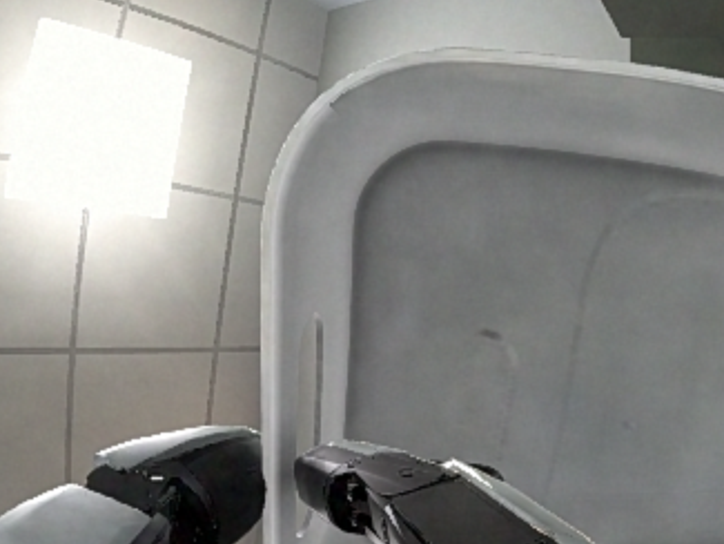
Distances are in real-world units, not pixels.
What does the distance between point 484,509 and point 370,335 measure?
12.7 cm

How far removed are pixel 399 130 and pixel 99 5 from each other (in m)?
1.824

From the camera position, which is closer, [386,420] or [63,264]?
[386,420]

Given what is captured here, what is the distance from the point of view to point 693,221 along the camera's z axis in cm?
19.2

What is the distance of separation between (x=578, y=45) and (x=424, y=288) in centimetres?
168.0

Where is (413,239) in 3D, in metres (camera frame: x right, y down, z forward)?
(0.019, -0.012, 0.203)

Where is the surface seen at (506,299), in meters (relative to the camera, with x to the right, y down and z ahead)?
(0.056, 0.010, 0.204)

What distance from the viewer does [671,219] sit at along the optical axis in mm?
193

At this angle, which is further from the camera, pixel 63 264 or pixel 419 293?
pixel 63 264

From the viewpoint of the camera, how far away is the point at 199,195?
192.7 cm

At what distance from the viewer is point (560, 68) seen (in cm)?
10.3

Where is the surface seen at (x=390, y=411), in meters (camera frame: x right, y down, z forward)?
(0.012, 0.056, 0.215)

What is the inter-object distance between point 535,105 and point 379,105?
4.4 centimetres

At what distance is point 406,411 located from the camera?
0.704 ft

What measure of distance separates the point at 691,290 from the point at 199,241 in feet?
6.255

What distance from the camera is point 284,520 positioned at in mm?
135

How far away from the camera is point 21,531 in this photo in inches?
2.62

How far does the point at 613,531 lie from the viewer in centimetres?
21.8

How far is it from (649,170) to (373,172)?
109mm

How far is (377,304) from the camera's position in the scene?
0.208 m
